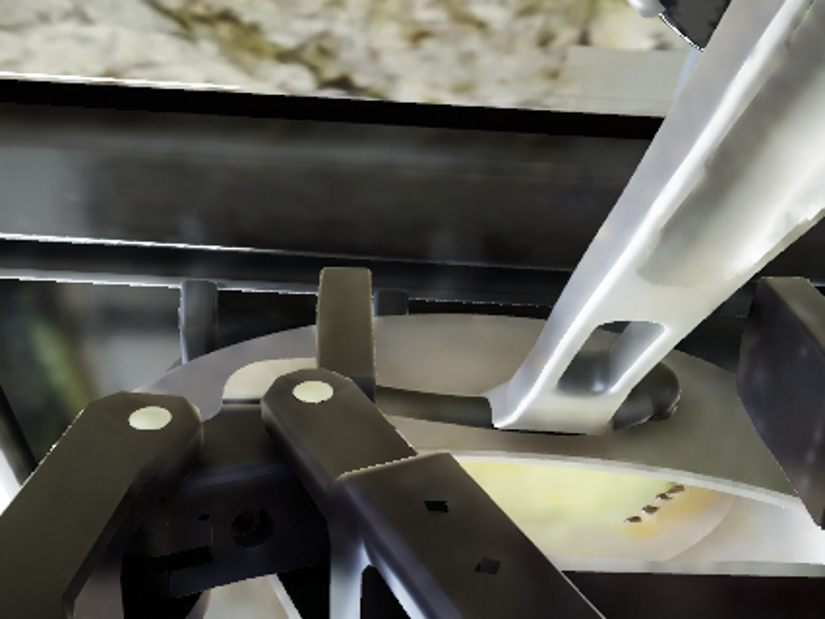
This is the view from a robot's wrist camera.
In the wrist camera image, what side-to-side and up-down translation aligns the tool tip with the spot at pixel (612, 324)?
(A) 3.3 cm to the right, 4.5 cm down
(B) 3.3 cm to the right, 4.5 cm up
(C) 3.3 cm to the left, 4.5 cm up
(D) 3.3 cm to the left, 4.5 cm down
(A) 3.3 cm to the right, 4.5 cm down
How far ahead of the fingertips, along the approach axis, is the spot at pixel (612, 324)?
(A) 3.9 cm
(B) 8.8 cm
(C) 5.9 cm
(D) 13.1 cm
(B) 8.8 cm
gripper pushed 2.7 cm where it points... still short of the spot at pixel (88, 18)?
(A) No
(B) Yes
(B) Yes
